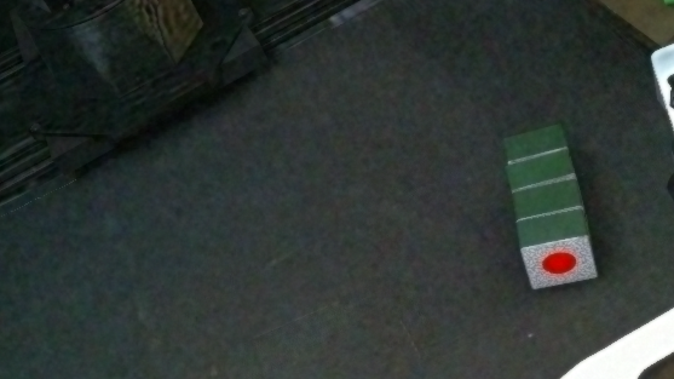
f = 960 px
I need the actual distance from the green sushi slice at 559,171 to point 40,248, not the on-screen one. Answer in a sentence.
Answer: My estimate is 0.395 m.
Tell me if point 433,36 is farther away than the green block at 556,242.
Answer: Yes
Determine whether point 518,362 or point 40,248 is closer to the camera. Answer in a sentence.
Answer: Pretty sure it's point 518,362.
Between point 500,103 and the green block at 556,242, how far is it? Answer in a sentence.
Answer: I'd say 0.169 m.
Tell me which of point 500,103 and the green sushi slice at 559,171 sits nearer to the lens. Answer in a sentence.
Answer: The green sushi slice at 559,171 is closest.
I'd like the distance from the camera to point 600,338. Tell me briefly.
Answer: About 0.514 m.
Out of point 173,237 and point 512,150, which one is the farther away? Tell me briefly.
Answer: Point 173,237, I'd say.
